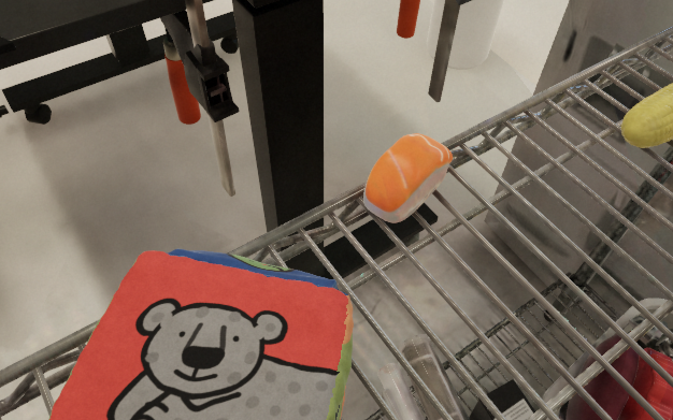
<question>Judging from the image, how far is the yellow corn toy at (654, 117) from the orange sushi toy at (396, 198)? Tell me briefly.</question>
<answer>Roughly 175 mm in a straight line.</answer>
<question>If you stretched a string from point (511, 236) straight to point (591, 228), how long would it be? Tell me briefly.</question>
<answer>Just about 871 mm.</answer>
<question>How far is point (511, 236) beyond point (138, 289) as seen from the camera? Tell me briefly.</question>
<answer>I'd say 959 mm.</answer>
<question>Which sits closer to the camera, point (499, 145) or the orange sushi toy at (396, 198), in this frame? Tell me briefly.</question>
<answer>The orange sushi toy at (396, 198) is closest.</answer>
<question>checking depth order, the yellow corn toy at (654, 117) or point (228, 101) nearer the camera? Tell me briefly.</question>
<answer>The yellow corn toy at (654, 117) is nearer the lens.</answer>
